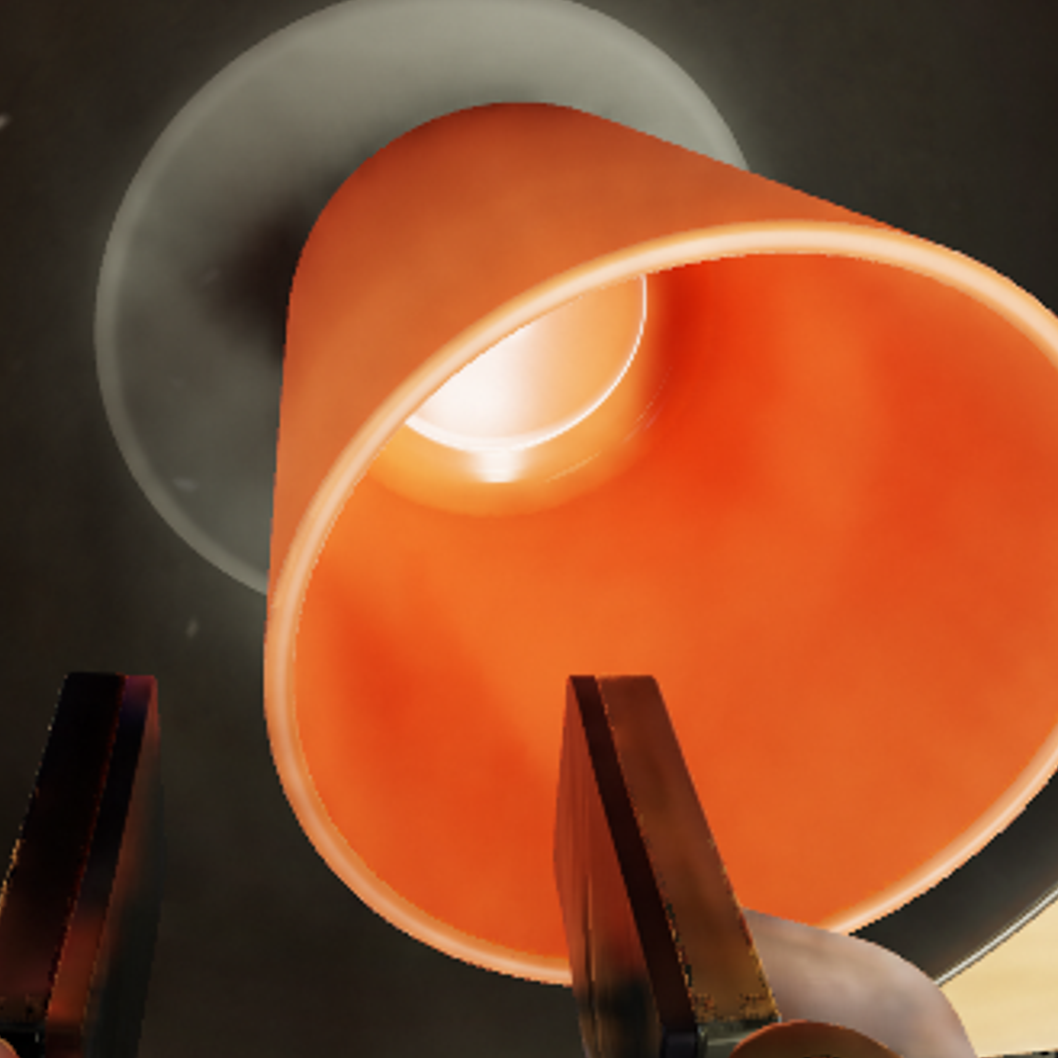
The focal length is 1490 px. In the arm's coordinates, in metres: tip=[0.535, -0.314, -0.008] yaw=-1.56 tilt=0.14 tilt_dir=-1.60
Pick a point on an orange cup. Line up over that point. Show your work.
Orange cup: pixel (709, 503)
Going straight down, the gripper lands at: (307, 551)
Error right in the image ≈ 0.055 m
Error up in the image ≈ -0.012 m (as if seen from straight overhead; perspective puts the point's pixel above the landing spot)
Image right, in the arm's axes = (cos(yaw), sin(yaw)) = (cos(-1.56), sin(-1.56)) = (0.011, -1.000)
Image up, in the arm's axes = (-sin(yaw), cos(yaw)) = (1.000, 0.011)
Move = error right × image right + error up × image up = 0.055 × (0.011, -1.000) + (-0.012) × (1.000, 0.011) = (-0.011, -0.055) m
Target = tip + move = (0.535, -0.314) + (-0.011, -0.055) = (0.524, -0.369) m
Length of the move = √((-0.011)² + (-0.055)²) = 0.056 m
Lined up already (within 0.02 m)? 0.056 ≥ 0.02, so no
